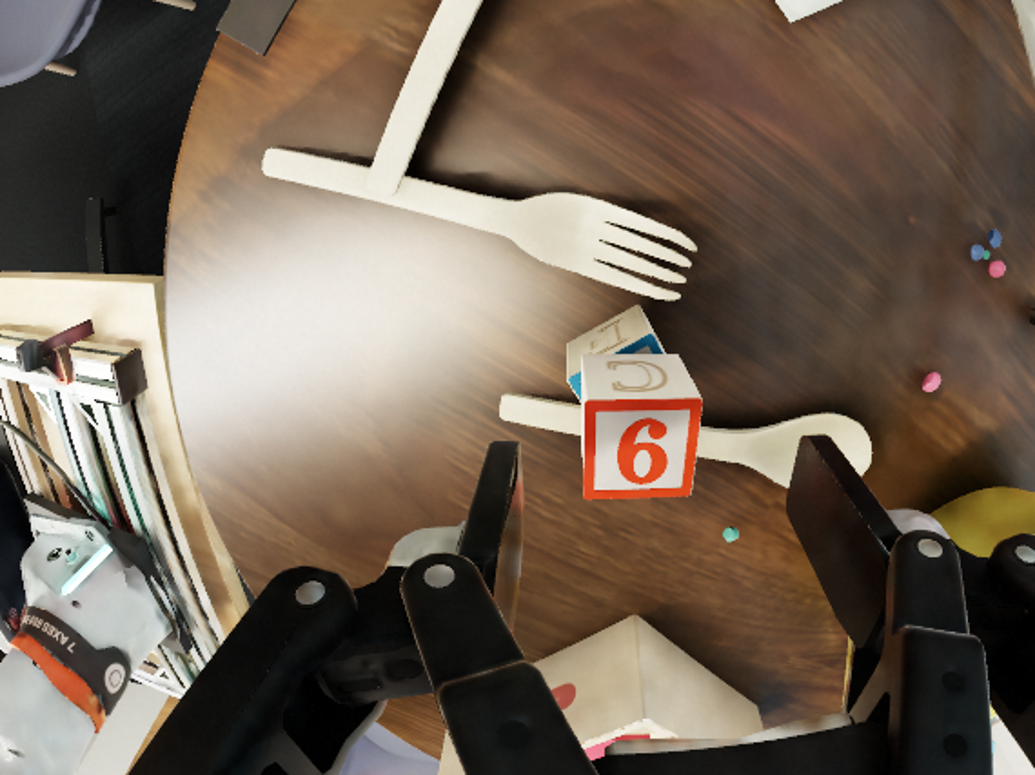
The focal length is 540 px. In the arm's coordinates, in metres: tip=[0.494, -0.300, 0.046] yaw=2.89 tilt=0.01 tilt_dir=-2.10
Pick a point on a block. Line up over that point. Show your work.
Block: at (623, 400)
Spot straight below the gripper: (654, 436)
Offset right in the image ≈ -0.008 m
Offset up in the image ≈ 0.010 m
Image right, in the arm's axes = (cos(yaw), sin(yaw)) = (cos(2.89), sin(2.89)) = (-0.969, 0.249)
Image up, in the arm's axes = (-sin(yaw), cos(yaw)) = (-0.249, -0.969)
Move = offset right × image right + offset up × image up = -0.008 × (-0.969, 0.249) + 0.010 × (-0.249, -0.969) = (0.005, -0.012) m
Goal = tip + move = (0.494, -0.300) + (0.005, -0.012) = (0.499, -0.312) m
Distance to move = √(0.005² + (-0.012)²) = 0.013 m
Lined up to begin with (within 0.02 m)? 0.013 < 0.02, so yes
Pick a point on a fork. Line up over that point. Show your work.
Fork: at (574, 233)
Spot straight below the gripper: (654, 436)
Offset right in the image ≈ -0.020 m
Offset up in the image ≈ 0.041 m
Image right, in the arm's axes = (cos(yaw), sin(yaw)) = (cos(2.89), sin(2.89)) = (-0.969, 0.249)
Image up, in the arm's axes = (-sin(yaw), cos(yaw)) = (-0.249, -0.969)
Move = offset right × image right + offset up × image up = -0.020 × (-0.969, 0.249) + 0.041 × (-0.249, -0.969) = (0.009, -0.045) m
Goal = tip + move = (0.494, -0.300) + (0.009, -0.045) = (0.503, -0.345) m
Distance to move = √(0.009² + (-0.045)²) = 0.046 m
Lined up to begin with (within 0.02 m)? 0.046 ≥ 0.02, so no
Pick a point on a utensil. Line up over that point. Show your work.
Utensil: at (427, 73)
Spot straight below the gripper: (654, 436)
Offset right in the image ≈ -0.063 m
Offset up in the image ≈ 0.094 m
Image right, in the arm's axes = (cos(yaw), sin(yaw)) = (cos(2.89), sin(2.89)) = (-0.969, 0.249)
Image up, in the arm's axes = (-sin(yaw), cos(yaw)) = (-0.249, -0.969)
Move = offset right × image right + offset up × image up = -0.063 × (-0.969, 0.249) + 0.094 × (-0.249, -0.969) = (0.038, -0.107) m
Goal = tip + move = (0.494, -0.300) + (0.038, -0.107) = (0.532, -0.407) m
Distance to move = √(0.038² + (-0.107)²) = 0.114 m
Lined up to begin with (within 0.02 m)? 0.114 ≥ 0.02, so no
